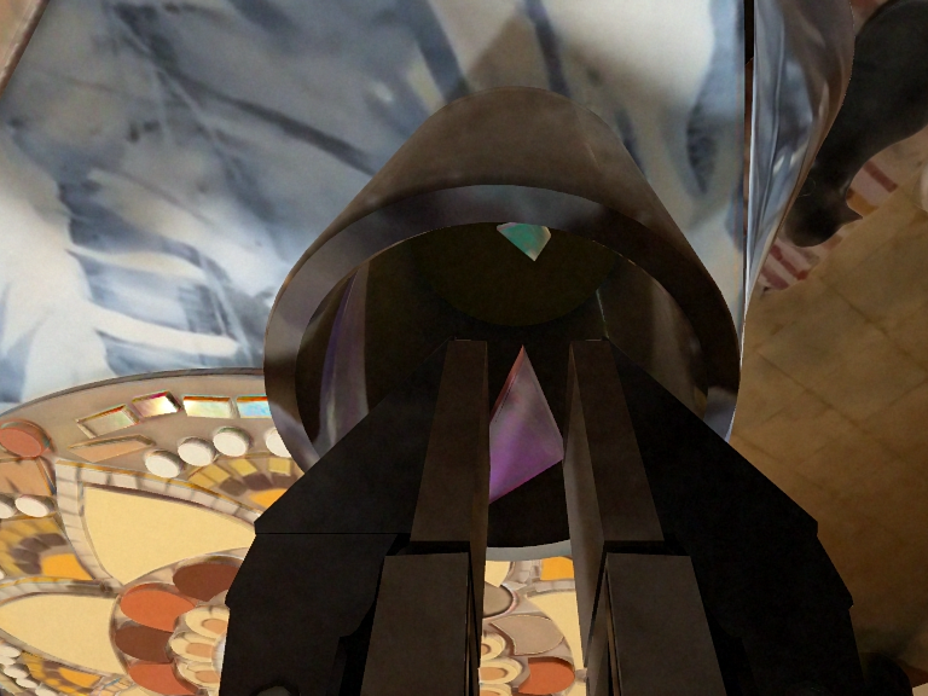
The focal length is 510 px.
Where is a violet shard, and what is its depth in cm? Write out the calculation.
Pixel: (520, 422)
Opposite edges: (489, 425), (556, 426)
Span in pixels = sqrt((556 - 489)^2 + (426 - 425)^2) = 67 px
Actual span ≈ 1.2 cm
Depth = focal length * actual span / span in pixels = 510 * 1.2 / 67 = 9.1 cm
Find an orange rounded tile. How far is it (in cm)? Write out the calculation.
Pixel: (163, 609)
Opposite edges: (130, 589), (178, 617)
Span in pixels = sqrt((178 - 130)^2 + (617 - 589)^2) = 56 px
Actual span ≈ 3.1 cm
Depth = focal length * actual span / span in pixels = 510 * 3.1 / 56 = 28.2 cm
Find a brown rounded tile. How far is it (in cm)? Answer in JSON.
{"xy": [189, 574], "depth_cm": 26.3}
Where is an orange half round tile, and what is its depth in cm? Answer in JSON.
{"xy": [560, 678], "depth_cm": 33.2}
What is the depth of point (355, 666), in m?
0.054
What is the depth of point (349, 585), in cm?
4.7
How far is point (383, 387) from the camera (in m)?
0.121
